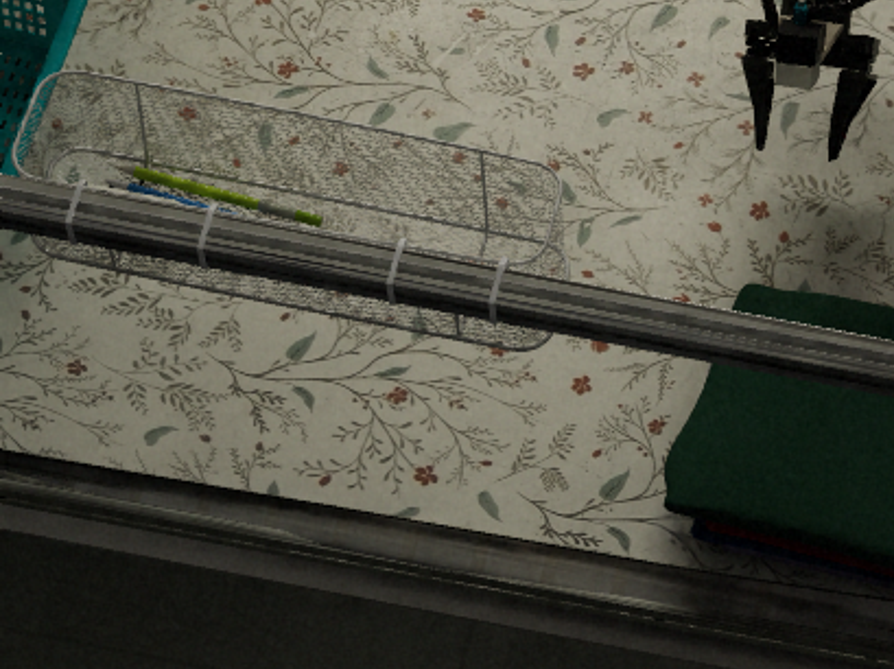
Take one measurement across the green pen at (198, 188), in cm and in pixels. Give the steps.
Actual size ≈ 16.5 cm
Endpoints: (114, 166), (323, 222)
Size in pixels = √((323 - 114)² + (222 - 166)²) = 216 px
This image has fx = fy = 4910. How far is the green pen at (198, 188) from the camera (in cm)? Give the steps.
Depth = focal length × actual size / size in pixels = 4910 × 16.5 / 216 = 375.1 cm
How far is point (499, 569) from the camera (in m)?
3.872
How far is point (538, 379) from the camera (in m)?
3.943
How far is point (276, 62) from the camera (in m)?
4.090
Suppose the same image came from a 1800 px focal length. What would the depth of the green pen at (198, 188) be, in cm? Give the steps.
Depth = focal length × actual size / size in pixels = 1800 × 16.5 / 216 = 137.5 cm
